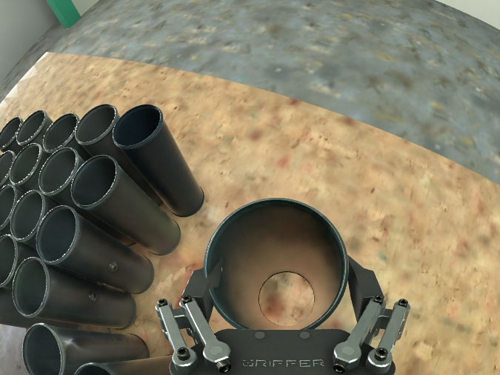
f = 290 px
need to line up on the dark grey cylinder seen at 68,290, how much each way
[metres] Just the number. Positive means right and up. -0.318, -0.124
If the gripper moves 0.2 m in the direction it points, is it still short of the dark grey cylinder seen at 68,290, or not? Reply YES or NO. NO.
